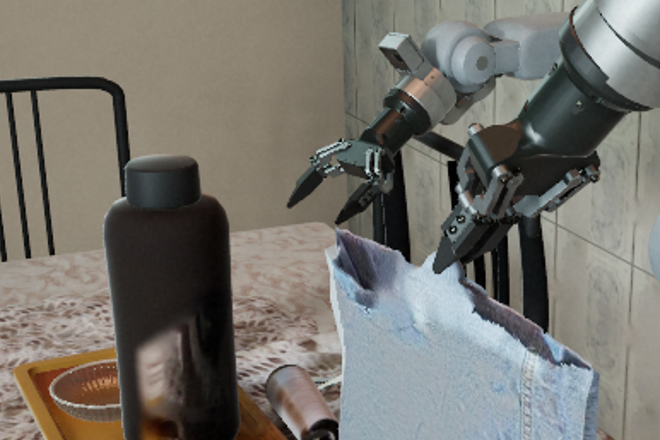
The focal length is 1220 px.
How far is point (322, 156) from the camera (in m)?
1.524
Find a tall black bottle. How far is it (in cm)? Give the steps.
Pixel: (161, 418)
Opposite edges: (114, 333), (234, 325)
Span in the image = √((234 - 114)² + (333 - 325)²) = 120 px
Real span ≈ 11.0 cm
Depth = focal length × real span / span in the image = 1220 × 11.0 / 120 = 111.8 cm
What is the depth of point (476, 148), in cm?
68.7
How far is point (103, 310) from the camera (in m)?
1.575
